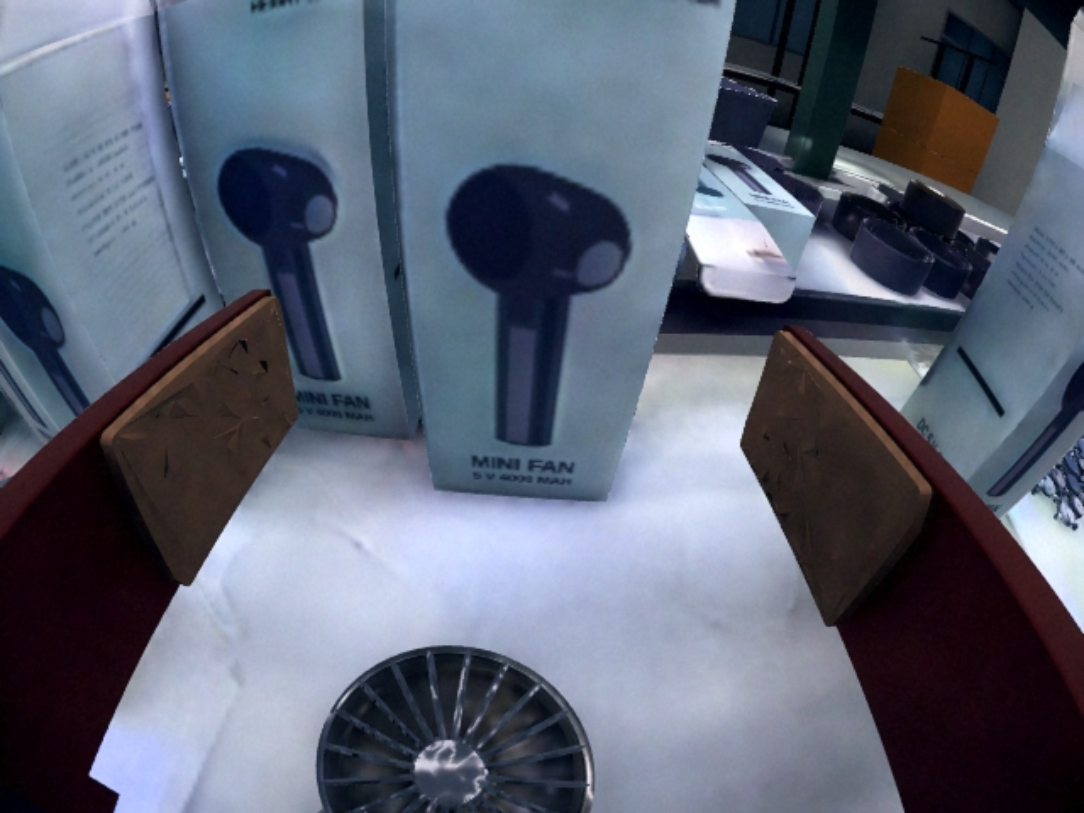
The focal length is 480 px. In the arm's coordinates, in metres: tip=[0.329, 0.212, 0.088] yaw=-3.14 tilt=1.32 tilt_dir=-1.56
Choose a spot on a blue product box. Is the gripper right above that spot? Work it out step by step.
Blue product box: pixel (593, 156)
Where the gripper would land: (509, 617)
Error right in the image ≈ 0.011 m
Error up in the image ≈ 0.050 m
Image right, in the arm's axes = (cos(yaw), sin(yaw)) = (cos(-3.14), sin(-3.14)) = (-1.000, -0.002)
Image up, in the arm's axes = (-sin(yaw), cos(yaw)) = (0.002, -1.000)
Move = error right * image right + error up * image up = 0.011 * (-1.000, -0.002) + 0.050 * (0.002, -1.000) = (-0.011, -0.050) m
Goal = tip + move = (0.329, 0.212) + (-0.011, -0.050) = (0.318, 0.162) m
Distance to move = sqrt((-0.011)^2 + (-0.050)^2) = 0.051 m
Lined up (within 0.02 m)? 0.051 >= 0.02, so no
